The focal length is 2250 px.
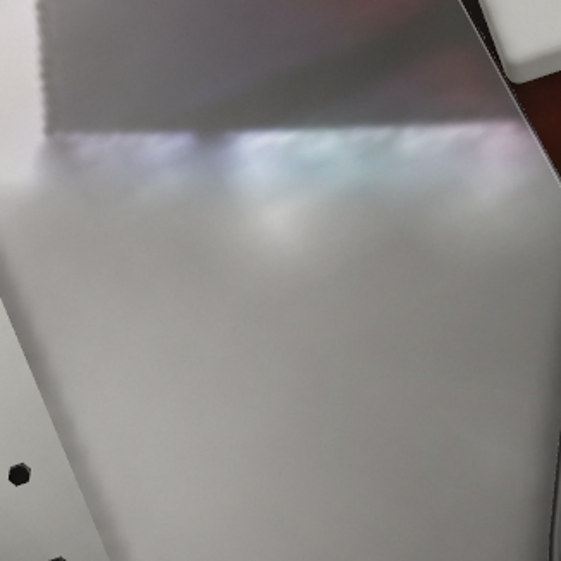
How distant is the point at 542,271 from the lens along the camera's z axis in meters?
0.551

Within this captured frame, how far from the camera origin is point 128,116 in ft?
1.914

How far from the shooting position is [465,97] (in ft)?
1.869

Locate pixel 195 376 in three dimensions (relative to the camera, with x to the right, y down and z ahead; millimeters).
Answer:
(-21, 24, 557)

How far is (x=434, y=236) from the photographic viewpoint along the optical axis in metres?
0.559

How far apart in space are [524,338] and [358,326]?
4.0cm

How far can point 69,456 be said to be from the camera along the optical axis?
555 millimetres

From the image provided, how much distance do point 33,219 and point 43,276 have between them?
0.63 inches

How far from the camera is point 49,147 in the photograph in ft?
1.917

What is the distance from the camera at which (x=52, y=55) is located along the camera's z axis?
1.946 ft

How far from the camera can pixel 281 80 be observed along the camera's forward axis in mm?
579

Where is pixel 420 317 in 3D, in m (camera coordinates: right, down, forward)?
(0.034, 0.009, 0.552)

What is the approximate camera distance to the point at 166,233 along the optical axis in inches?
22.46

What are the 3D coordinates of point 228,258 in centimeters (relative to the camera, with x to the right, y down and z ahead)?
(-1.3, -0.5, 56.5)

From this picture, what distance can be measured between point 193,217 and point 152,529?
80mm
